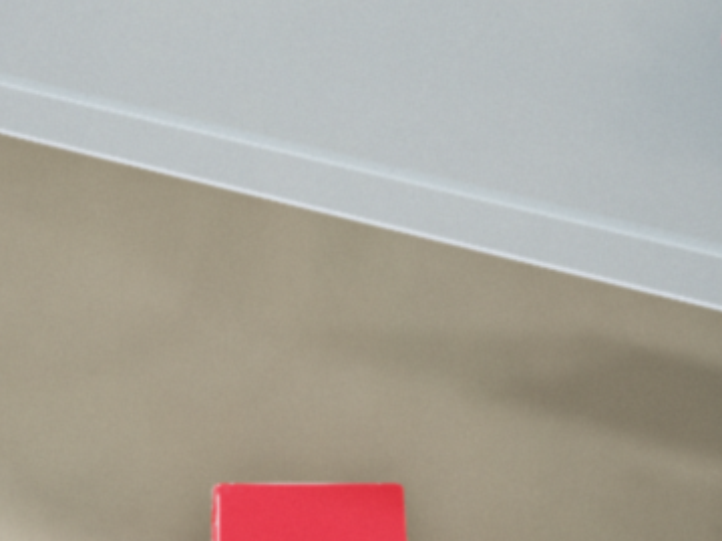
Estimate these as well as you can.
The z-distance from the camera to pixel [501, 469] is 28 centimetres.
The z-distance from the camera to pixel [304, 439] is 28 centimetres.
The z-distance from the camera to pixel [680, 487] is 28 centimetres.
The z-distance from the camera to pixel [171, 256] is 30 centimetres.
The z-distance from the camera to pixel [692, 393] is 29 centimetres.
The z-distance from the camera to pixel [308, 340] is 29 centimetres.
